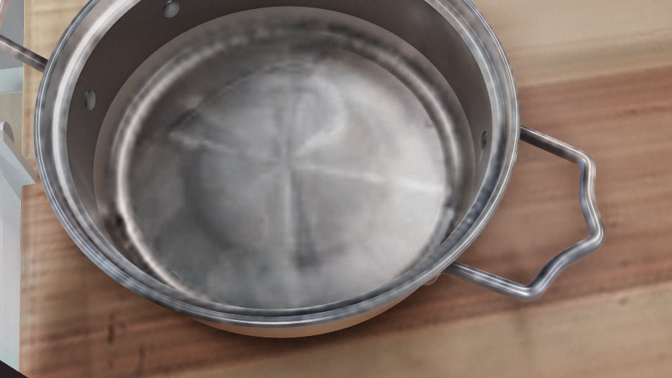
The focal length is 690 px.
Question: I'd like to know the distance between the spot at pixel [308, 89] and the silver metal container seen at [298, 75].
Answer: 0.2 inches.

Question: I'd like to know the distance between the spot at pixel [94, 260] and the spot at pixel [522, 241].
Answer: 3.7 inches.

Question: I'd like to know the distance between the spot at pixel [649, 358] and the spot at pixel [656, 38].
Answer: 3.7 inches.

